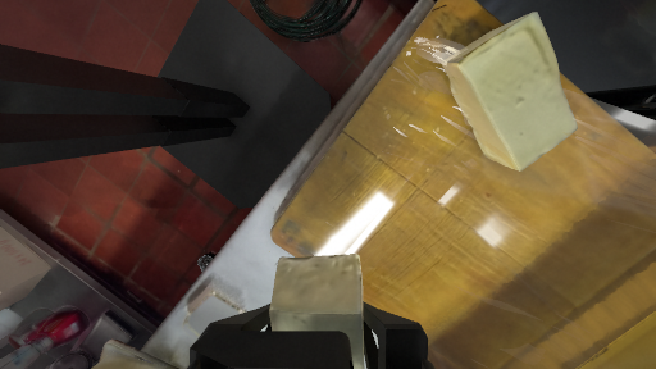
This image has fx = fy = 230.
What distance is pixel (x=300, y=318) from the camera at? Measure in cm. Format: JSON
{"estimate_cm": 13.6}
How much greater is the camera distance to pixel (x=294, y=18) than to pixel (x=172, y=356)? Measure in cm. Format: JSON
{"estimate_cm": 54.1}
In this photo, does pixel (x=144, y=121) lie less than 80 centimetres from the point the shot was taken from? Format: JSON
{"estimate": true}
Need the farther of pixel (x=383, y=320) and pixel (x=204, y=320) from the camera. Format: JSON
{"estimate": "pixel (x=204, y=320)"}
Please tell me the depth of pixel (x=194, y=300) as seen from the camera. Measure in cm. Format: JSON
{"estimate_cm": 40.2}
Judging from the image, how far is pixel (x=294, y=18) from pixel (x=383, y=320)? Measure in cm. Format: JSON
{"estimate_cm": 117.0}
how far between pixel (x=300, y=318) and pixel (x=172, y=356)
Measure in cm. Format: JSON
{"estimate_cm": 48.5}
